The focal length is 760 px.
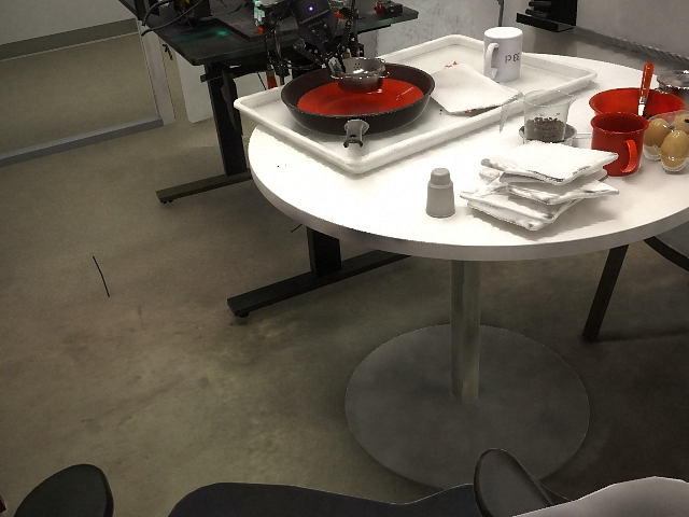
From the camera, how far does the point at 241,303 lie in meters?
2.185

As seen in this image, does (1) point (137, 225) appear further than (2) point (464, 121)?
Yes

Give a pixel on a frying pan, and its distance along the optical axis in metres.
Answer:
(307, 120), 1.460 metres

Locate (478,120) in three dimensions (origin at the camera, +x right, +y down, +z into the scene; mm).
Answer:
(252, -260, 1431)

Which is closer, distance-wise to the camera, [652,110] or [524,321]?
[652,110]

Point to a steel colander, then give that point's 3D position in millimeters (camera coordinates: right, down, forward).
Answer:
[365, 65], at (43, -394, 1554)

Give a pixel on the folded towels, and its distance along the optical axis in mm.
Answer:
(558, 168), 1128 mm

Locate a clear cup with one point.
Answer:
(552,125)

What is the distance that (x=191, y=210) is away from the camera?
110.96 inches

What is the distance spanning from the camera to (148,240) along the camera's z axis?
2649mm

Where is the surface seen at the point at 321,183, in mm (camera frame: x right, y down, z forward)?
(-40, -129, 1312)

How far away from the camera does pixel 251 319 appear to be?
2.209m

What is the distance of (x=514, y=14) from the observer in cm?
278.4

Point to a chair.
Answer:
(613, 271)

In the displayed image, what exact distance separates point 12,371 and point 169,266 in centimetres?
59.8

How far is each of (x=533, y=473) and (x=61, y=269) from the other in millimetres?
1667

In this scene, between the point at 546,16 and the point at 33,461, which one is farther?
the point at 546,16

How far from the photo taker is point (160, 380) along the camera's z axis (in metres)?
2.006

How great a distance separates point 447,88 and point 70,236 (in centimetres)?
166.9

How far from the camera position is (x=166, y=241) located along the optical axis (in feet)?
8.640

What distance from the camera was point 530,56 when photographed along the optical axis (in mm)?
1722

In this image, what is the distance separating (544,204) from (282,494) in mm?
558
